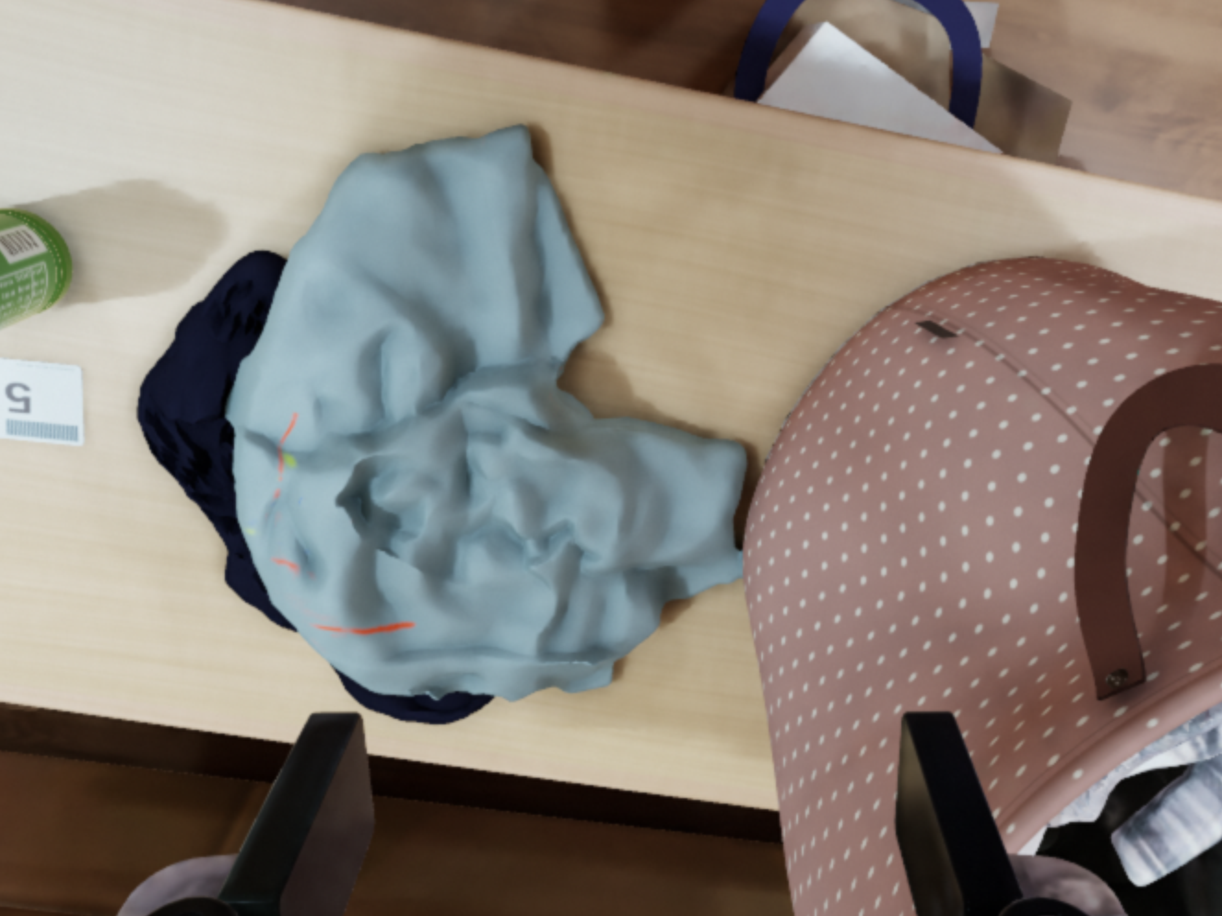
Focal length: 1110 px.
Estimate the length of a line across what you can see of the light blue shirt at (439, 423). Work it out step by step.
True size ≈ 35.5 cm
Endpoints: (309, 230), (611, 679)
Size in pixels = √((611 - 309)² + (679 - 230)²) = 541 px
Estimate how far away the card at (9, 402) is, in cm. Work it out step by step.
True size ≈ 5.3 cm
Endpoints: (6, 438), (14, 359)
Size in pixels = √((14 - 6)² + (438 - 359)²) = 79 px
Distance = focal length × true size / size in pixels = 1110 × 5.3 / 79 = 74.5 cm
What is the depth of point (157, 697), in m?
0.774
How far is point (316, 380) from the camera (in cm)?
63.4
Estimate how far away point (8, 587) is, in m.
0.745
